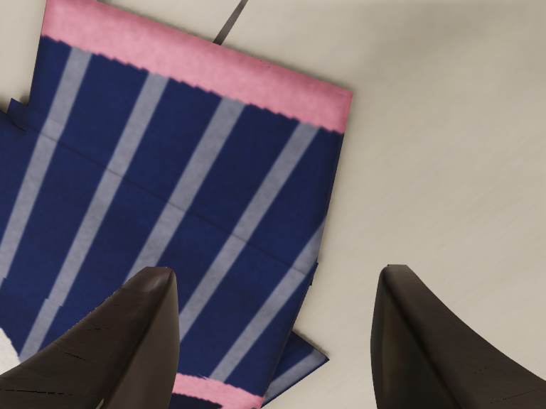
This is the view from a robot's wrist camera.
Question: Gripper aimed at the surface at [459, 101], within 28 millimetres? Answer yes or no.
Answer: No.

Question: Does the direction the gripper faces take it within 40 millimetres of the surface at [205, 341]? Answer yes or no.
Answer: No.

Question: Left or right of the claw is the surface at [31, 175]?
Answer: Left.

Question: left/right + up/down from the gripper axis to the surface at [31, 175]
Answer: Left 89 millimetres and down 18 millimetres.

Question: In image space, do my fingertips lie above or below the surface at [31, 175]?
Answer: Below.

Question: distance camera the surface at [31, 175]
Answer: About 229 millimetres.

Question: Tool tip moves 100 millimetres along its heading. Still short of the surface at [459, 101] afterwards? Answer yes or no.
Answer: No.

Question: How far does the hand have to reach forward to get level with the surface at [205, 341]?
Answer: About 103 millimetres.

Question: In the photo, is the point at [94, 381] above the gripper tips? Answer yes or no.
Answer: No.

